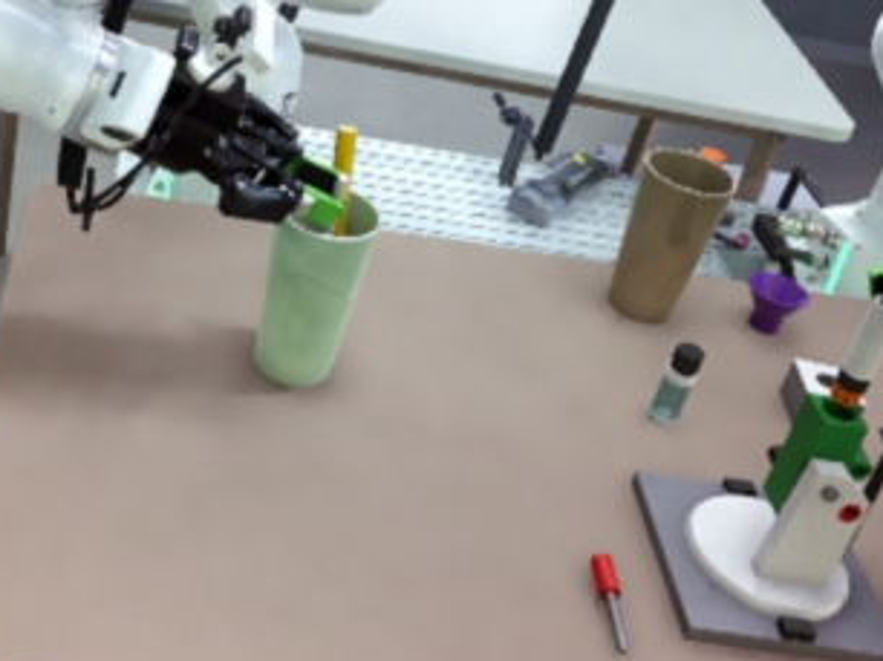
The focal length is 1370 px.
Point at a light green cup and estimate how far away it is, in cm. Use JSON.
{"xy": [318, 266], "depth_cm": 110.8}
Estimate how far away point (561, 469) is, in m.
1.148
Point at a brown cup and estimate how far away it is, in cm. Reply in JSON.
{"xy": [685, 206], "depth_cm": 129.3}
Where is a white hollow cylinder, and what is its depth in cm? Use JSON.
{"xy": [872, 350], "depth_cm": 96.3}
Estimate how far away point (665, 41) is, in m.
2.141
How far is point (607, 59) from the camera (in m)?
2.032
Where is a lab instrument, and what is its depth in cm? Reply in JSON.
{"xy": [797, 581], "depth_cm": 103.9}
